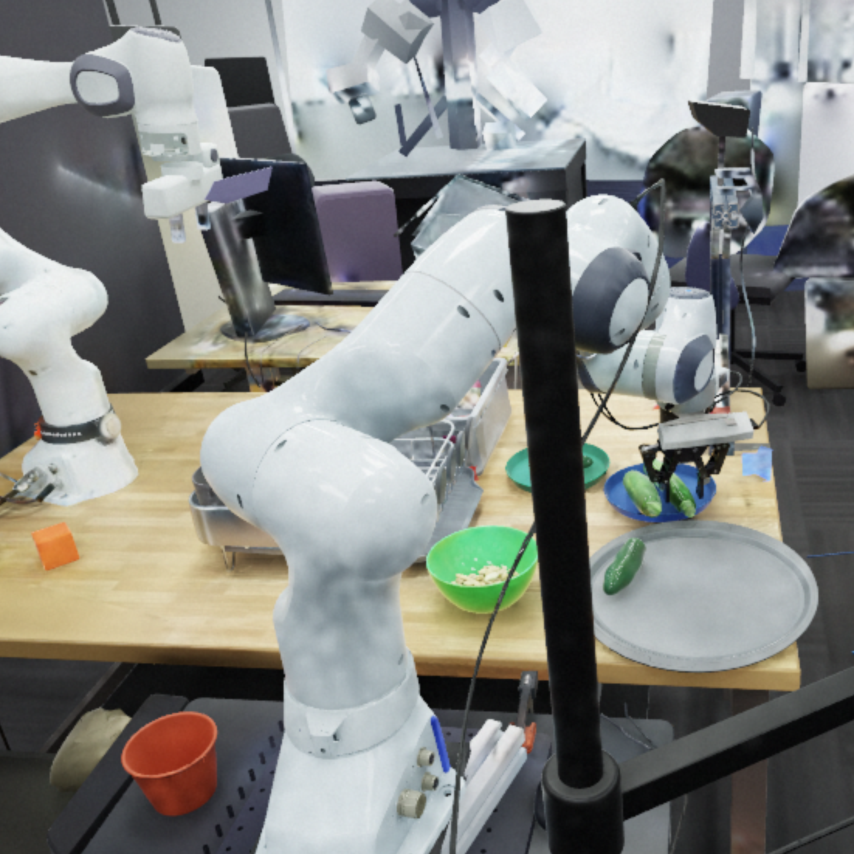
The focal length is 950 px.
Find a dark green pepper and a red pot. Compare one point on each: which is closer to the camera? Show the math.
Dark green pepper: at (614, 580), depth: about 130.9 cm
Red pot: at (168, 781), depth: about 96.9 cm
Compare the depths: 96.9 < 130.9
Closer to the camera: red pot
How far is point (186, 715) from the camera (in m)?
1.043
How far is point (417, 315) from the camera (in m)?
0.794
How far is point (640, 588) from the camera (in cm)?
133.8
